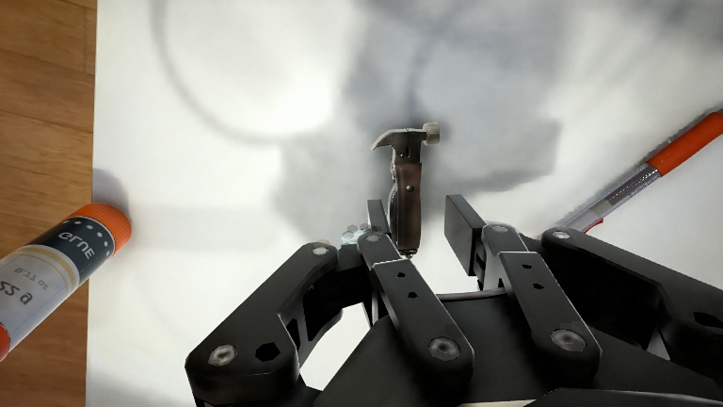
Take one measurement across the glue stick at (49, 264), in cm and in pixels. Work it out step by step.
Real size ≈ 2.6 cm
Endpoints: (29, 242), (74, 291)
Apparent size = sqrt((74 - 29)^2 + (291 - 242)^2) = 67 px
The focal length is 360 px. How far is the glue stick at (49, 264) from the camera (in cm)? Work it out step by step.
Depth = focal length * real size / apparent size = 360 * 2.6 / 67 = 14.0 cm
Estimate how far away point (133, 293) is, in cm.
20.6
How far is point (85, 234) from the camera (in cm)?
16.0
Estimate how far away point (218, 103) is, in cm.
16.9
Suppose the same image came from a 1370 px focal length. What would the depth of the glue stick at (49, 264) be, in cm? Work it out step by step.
Depth = focal length * real size / apparent size = 1370 * 2.6 / 67 = 53.2 cm
